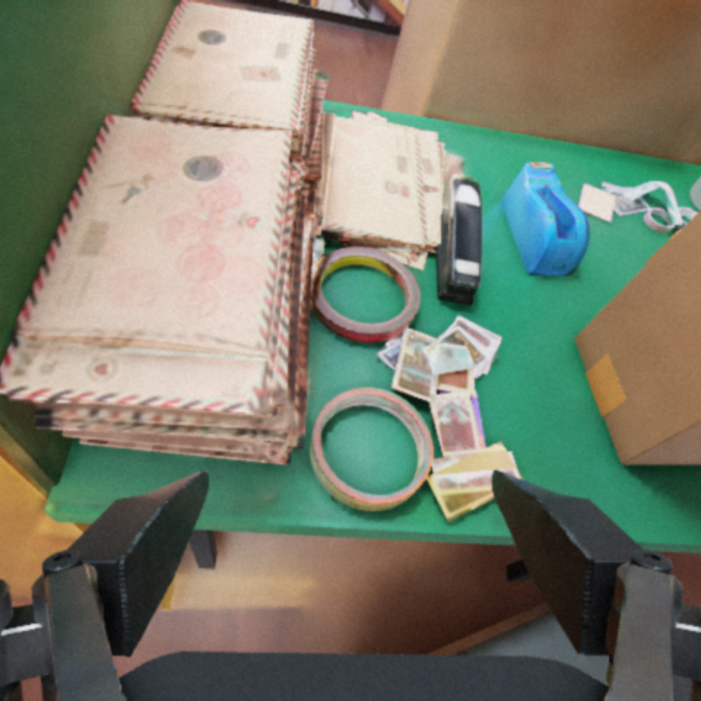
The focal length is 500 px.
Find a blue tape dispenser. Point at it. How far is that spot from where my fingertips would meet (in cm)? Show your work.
Where the fingertips would meet: pixel (350, 472), depth ≈ 16.1 cm
Blue tape dispenser: pixel (551, 244), depth ≈ 47.0 cm
Ahead = object depth - fingertip depth = 47.0 - 16.1 = 30.9 cm
Right of the fingertips ≈ 19.4 cm
Down from the fingertips ≈ -13.9 cm
Distance = √(ahead² + right² + down²) = √(30.9² + 19.4² + (-13.9)²) = 39.0 cm
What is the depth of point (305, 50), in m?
0.460
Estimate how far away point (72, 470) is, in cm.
32.4
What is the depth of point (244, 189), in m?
0.313
